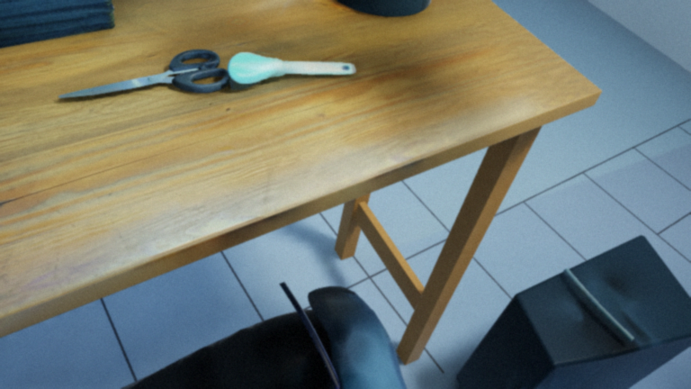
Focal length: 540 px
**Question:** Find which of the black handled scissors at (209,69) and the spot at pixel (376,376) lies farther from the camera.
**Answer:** The black handled scissors at (209,69), I'd say.

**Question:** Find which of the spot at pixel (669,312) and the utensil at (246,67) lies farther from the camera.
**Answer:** The spot at pixel (669,312), I'd say.

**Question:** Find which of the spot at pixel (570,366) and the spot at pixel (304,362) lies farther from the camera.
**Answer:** The spot at pixel (570,366), I'd say.

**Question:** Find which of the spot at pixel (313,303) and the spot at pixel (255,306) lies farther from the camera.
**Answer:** The spot at pixel (255,306), I'd say.

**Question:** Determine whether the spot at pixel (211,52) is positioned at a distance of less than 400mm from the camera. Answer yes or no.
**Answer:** No

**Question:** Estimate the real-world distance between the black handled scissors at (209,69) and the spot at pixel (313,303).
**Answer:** approx 266mm

